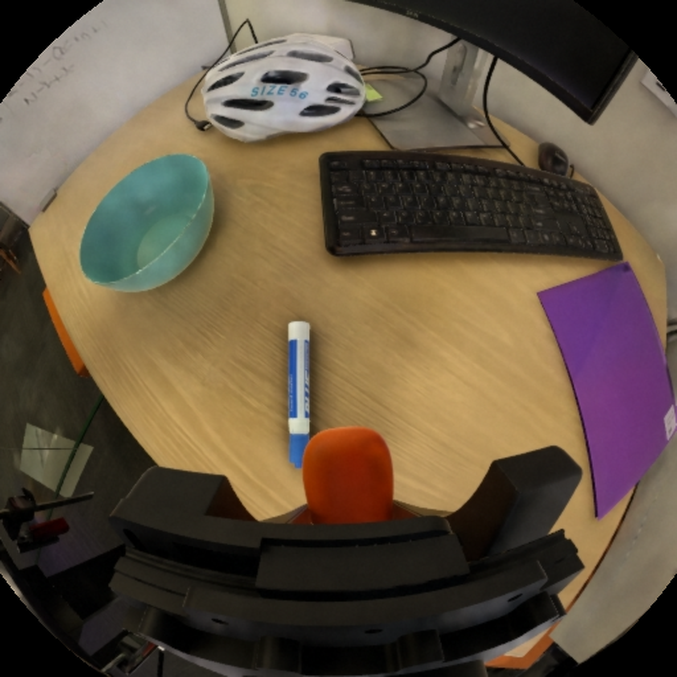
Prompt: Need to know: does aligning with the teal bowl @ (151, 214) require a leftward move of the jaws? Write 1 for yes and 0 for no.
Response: 1

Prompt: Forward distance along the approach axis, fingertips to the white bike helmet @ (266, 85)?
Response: Around 21.3 cm forward.

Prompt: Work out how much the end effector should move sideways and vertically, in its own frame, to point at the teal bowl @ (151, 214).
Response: It's 24.3 cm left and 20.2 cm up.

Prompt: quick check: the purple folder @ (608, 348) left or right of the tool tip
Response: I'd say right.

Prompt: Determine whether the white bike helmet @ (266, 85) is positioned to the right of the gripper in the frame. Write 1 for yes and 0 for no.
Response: 0

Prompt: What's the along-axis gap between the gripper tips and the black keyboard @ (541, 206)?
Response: 19.1 cm forward.

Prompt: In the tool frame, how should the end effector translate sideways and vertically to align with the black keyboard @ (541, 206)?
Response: It's 25.2 cm right and 21.3 cm up.

